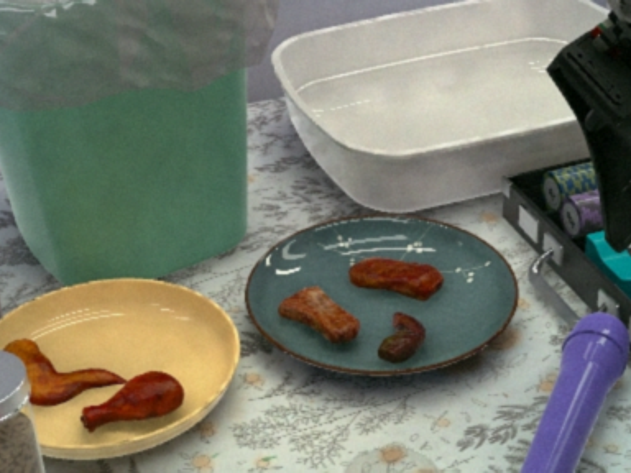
How far is the red brown chicken drumstick at (155,393) away from the black poker chip case at (549,240)? Measure in mm.
Roughly 356mm in a straight line.
The spot at (451,94) farther than the purple cylinder at (608,337) by? Measure in mm.
Close to 418mm.
Looking at this photo, what's the depth of the spot at (198,337)? Measure in mm.
1019mm from the camera.
Length of the straight line joining the spot at (198,337) and the purple cylinder at (608,337)? Measure in mm.
The distance is about 314mm.
